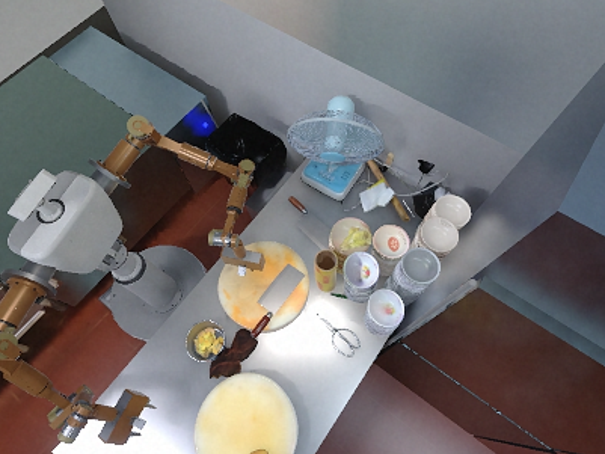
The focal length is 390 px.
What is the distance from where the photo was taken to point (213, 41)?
201.0cm

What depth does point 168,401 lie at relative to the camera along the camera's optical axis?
5.018 feet

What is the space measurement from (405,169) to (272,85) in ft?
2.610

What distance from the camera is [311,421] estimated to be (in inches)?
58.80

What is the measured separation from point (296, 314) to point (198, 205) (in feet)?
4.899

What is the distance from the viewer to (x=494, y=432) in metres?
1.738

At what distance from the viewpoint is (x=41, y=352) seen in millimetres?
2404

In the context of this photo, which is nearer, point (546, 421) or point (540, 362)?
point (540, 362)

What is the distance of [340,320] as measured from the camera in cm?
164.1

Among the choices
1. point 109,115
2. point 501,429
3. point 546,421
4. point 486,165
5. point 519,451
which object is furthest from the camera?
point 109,115

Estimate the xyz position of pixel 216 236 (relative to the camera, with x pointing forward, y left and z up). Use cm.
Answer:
(132.2, 29.1, -3.0)

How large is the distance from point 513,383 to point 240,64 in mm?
1816

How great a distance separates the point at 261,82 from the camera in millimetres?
2027

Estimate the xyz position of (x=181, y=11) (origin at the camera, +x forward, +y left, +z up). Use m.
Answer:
(1.974, 0.619, 1.105)

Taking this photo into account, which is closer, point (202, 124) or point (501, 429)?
point (501, 429)

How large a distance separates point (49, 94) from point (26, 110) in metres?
0.151

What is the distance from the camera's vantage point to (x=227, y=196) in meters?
2.811
